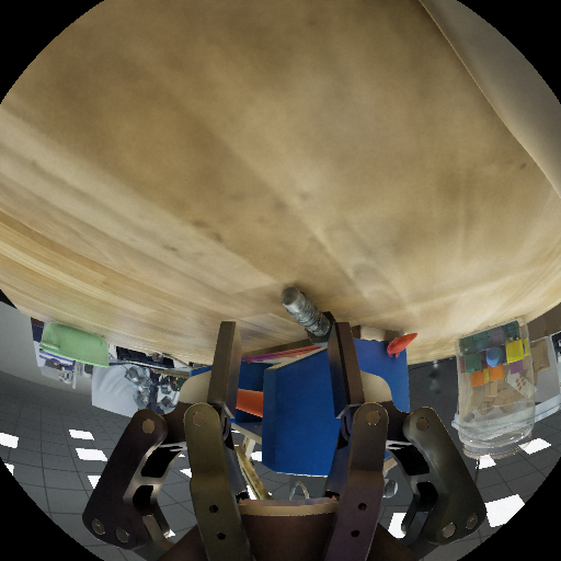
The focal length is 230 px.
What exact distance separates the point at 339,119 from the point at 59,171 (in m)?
0.065

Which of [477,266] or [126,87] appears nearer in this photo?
[126,87]

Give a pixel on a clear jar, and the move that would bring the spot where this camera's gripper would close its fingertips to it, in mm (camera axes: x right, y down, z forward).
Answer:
(485,403), offset (264, 136, 74)

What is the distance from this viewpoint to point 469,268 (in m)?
0.076

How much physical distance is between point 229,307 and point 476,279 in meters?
0.133

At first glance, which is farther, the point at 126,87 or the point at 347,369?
the point at 347,369

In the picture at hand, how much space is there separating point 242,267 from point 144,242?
3.6 centimetres

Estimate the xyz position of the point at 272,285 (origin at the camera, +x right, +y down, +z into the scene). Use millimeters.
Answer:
(-3, 2, 94)

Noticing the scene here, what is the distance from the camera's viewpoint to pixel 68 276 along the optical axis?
89 millimetres

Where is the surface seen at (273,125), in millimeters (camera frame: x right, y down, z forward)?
(-1, -26, 33)

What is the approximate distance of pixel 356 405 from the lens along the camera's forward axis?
0.230 ft

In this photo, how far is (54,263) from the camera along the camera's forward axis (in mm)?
75

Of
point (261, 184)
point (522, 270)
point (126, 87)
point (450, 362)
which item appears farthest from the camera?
point (450, 362)

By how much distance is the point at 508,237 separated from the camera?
5.2cm

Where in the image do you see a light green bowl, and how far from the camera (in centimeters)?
(95, 354), 29.1 centimeters

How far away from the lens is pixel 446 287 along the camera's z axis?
0.310 ft

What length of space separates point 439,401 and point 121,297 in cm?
204.2

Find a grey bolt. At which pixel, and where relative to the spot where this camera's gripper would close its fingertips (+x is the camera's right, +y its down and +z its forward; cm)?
(320, 334), offset (1.9, 0.5, 1.5)

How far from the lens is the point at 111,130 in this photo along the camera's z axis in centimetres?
2.9

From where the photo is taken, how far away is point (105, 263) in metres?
0.077
